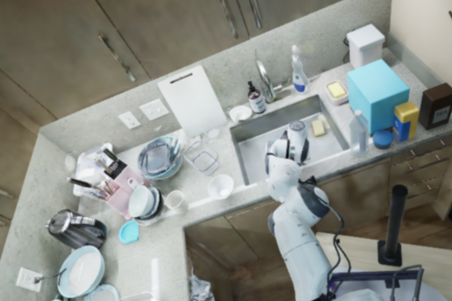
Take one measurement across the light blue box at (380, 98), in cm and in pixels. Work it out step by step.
True span ≈ 26.8 cm
Edge pixels: (358, 67), (394, 118)
Apparent span = √((394 − 358)² + (118 − 67)²) = 62 px
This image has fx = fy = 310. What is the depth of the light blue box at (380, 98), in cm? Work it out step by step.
Distance from the camera = focal length × true span / apparent span = 310 × 26.8 / 62 = 134.0 cm
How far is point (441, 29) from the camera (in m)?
1.245
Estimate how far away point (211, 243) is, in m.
1.704
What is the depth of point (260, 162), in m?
1.716
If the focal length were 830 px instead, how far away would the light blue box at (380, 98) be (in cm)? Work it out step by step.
Distance from the camera = focal length × true span / apparent span = 830 × 26.8 / 62 = 358.8 cm
